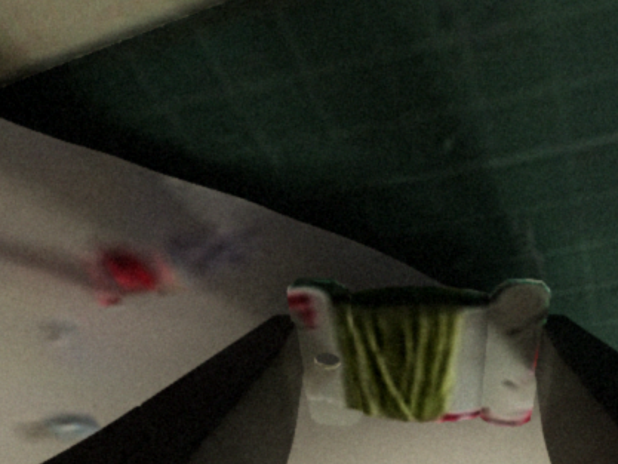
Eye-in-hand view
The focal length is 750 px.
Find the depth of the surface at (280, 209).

around 11.4 cm

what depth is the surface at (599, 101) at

around 9.4 cm

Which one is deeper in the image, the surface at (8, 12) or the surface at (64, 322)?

the surface at (64, 322)

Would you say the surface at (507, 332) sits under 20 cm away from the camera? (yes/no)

yes

